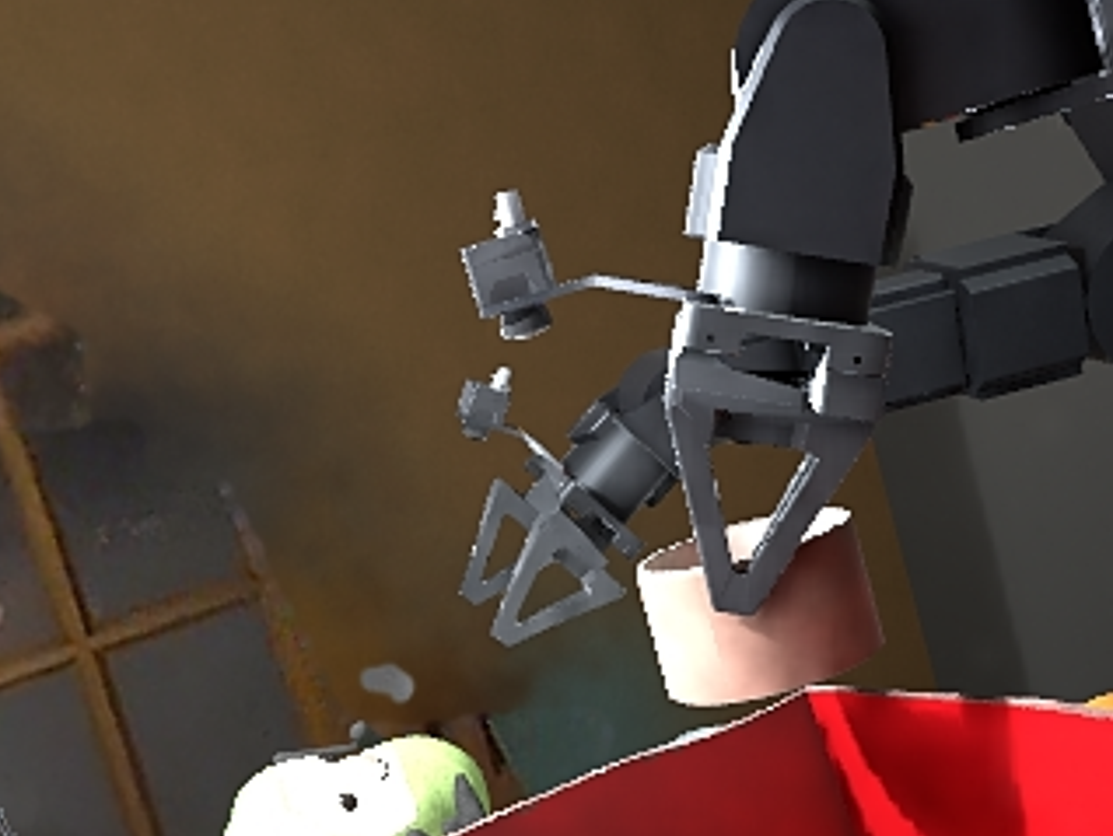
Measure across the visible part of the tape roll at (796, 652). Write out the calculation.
Real span ≈ 7.6 cm
Opposite edges: (654, 637), (867, 582)
Apparent span = sqrt((867 - 654)^2 + (637 - 582)^2) = 220 px
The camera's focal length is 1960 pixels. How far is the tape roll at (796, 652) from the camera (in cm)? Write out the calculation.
Distance = focal length * real span / apparent span = 1960 * 7.6 / 220 = 67.7 cm
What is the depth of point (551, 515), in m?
1.16
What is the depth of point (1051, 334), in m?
1.24
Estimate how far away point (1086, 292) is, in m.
1.25
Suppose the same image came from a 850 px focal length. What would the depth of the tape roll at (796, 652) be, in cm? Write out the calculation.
Distance = focal length * real span / apparent span = 850 * 7.6 / 220 = 29.4 cm
